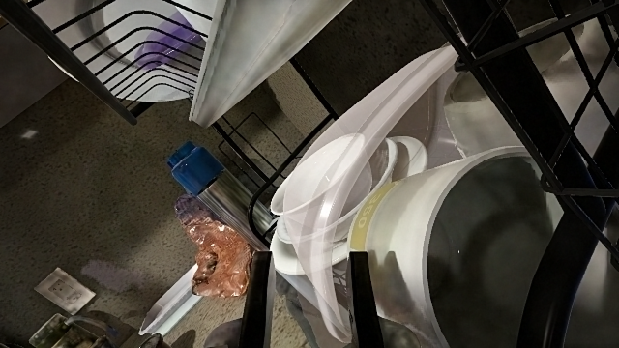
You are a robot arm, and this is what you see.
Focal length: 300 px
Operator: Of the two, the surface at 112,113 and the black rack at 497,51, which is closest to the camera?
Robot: The nearer one is the black rack at 497,51.
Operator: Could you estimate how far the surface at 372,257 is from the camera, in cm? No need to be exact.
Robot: 14 cm.
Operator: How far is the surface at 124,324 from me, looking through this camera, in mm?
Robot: I'd estimate 805 mm.
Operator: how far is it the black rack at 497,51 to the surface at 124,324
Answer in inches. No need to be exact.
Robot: About 40 in, straight-line.
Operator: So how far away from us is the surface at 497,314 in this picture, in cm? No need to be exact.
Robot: Approximately 16 cm.
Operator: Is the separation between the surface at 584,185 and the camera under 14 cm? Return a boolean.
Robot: true
